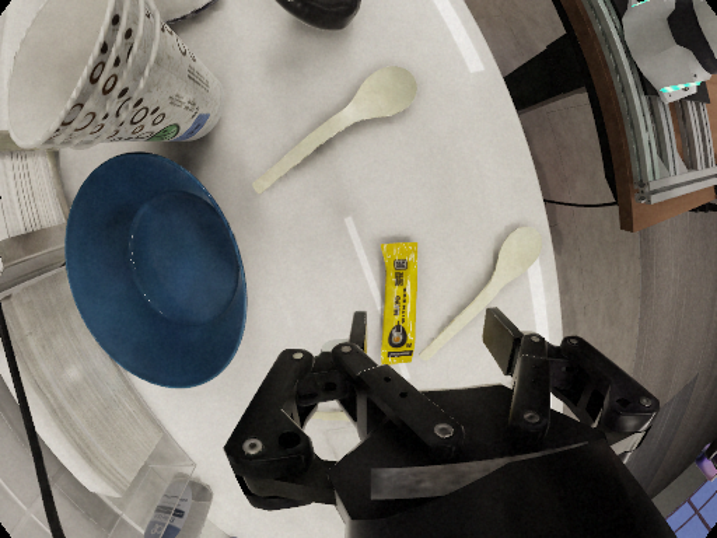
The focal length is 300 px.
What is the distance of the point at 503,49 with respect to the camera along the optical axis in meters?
0.89

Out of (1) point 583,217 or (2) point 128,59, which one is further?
(1) point 583,217

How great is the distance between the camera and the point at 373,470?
0.06 meters

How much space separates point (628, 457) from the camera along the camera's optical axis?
0.06m

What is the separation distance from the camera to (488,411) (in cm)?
8.0

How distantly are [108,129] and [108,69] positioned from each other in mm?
38

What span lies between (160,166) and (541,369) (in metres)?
0.23

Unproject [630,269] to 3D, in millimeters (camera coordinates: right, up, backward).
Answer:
(1426, -4, -1131)

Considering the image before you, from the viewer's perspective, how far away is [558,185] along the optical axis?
1033mm

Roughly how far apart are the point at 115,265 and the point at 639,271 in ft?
6.44

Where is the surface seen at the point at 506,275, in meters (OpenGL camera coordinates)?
(0.123, -0.005, -0.231)

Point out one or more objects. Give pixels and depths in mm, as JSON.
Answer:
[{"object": "plastic spoon", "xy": [383, 90], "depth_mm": 198}, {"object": "blue bowl", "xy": [129, 289], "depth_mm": 224}, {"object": "yellow packet", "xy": [404, 338], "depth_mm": 243}, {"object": "paper cups", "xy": [182, 91], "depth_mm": 133}]

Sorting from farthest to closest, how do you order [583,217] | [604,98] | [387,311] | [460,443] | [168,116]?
[583,217]
[604,98]
[387,311]
[168,116]
[460,443]

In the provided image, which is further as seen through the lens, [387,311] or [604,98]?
[604,98]

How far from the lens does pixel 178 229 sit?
0.725 feet

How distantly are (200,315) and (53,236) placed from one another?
0.18 metres

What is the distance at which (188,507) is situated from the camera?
270 mm

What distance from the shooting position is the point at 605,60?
0.28 metres
